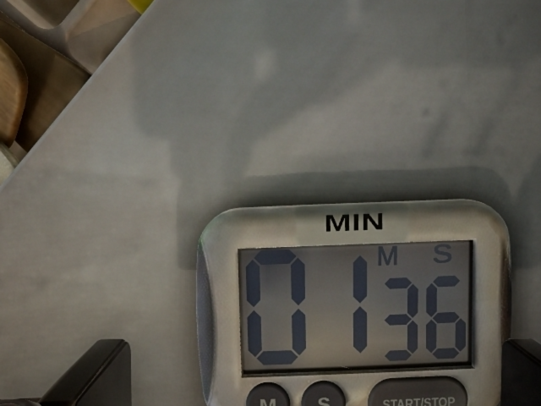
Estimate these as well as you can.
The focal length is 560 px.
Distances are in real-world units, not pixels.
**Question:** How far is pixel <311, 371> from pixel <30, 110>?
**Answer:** 7.3 inches

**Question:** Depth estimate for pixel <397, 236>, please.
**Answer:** 5.8 inches

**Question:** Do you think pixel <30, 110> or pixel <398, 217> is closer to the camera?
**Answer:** Pixel <398, 217>

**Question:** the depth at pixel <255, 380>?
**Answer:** 5.9 inches

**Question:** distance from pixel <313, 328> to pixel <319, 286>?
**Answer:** 0.5 inches

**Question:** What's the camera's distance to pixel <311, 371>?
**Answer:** 5.9 inches

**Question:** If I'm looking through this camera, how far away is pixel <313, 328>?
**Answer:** 5.9 inches

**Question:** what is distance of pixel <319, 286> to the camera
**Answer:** 5.9 inches

